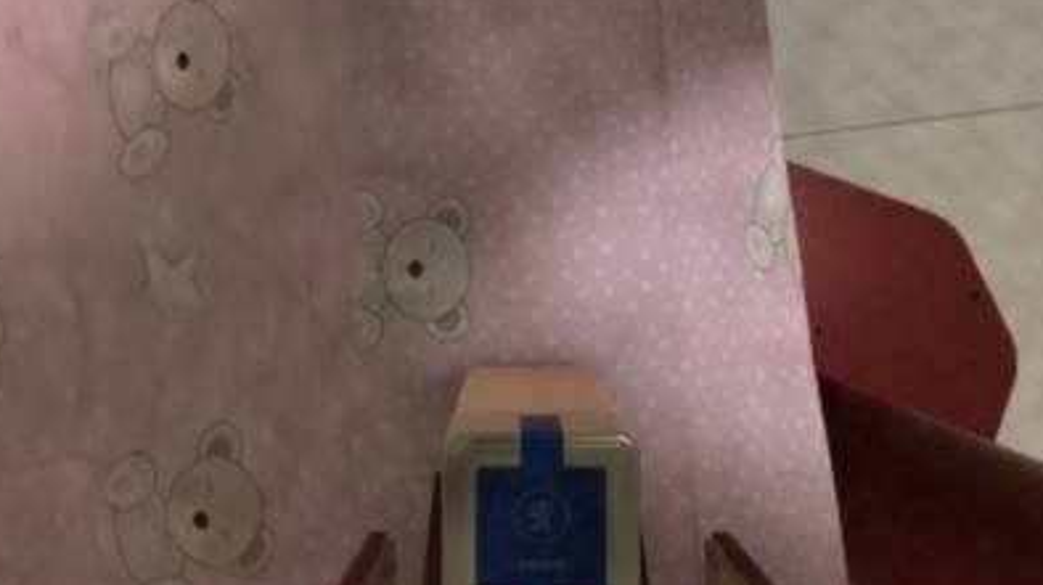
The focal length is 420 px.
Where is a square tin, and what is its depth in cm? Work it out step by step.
Pixel: (480, 385)
Edges: (458, 397), (605, 392)
Size in pixels = √((605 - 458)² + (397 - 392)²) = 147 px
Physical size ≈ 4.4 cm
Distance from the camera = focal length · physical size / size in pixels = 420 · 4.4 / 147 = 12.6 cm
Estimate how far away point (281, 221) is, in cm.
15.9
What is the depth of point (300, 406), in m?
0.157
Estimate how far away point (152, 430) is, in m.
0.157
